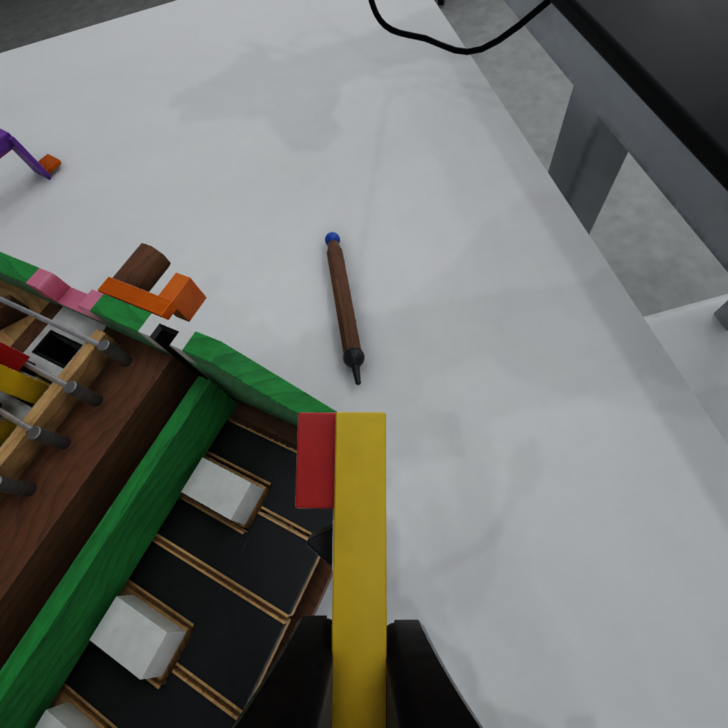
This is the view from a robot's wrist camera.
Is the prop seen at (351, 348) beyond where the jaws end up after a 100 millimetres advance along their pointing direction?
A: Yes
B: No
A
How far left/right must the TCP travel to sit in line with the prop?
Left 7 millimetres
Should the arm shift up or down, in the image from its camera, to be aimed at the prop?
A: down
B: up
B
